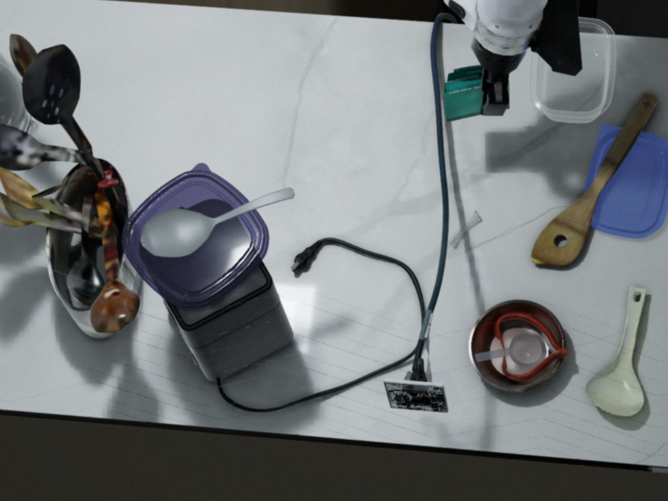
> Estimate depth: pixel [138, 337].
Around 3.7 meters.
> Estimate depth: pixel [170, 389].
Around 3.7 meters.
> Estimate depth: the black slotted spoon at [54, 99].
Around 3.5 meters.
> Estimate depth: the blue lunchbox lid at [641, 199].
Around 3.7 meters.
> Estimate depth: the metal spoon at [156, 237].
Around 3.5 meters.
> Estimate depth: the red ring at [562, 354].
Around 3.6 meters.
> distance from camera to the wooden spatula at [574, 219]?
Around 3.7 meters.
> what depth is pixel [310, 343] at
Around 3.7 meters.
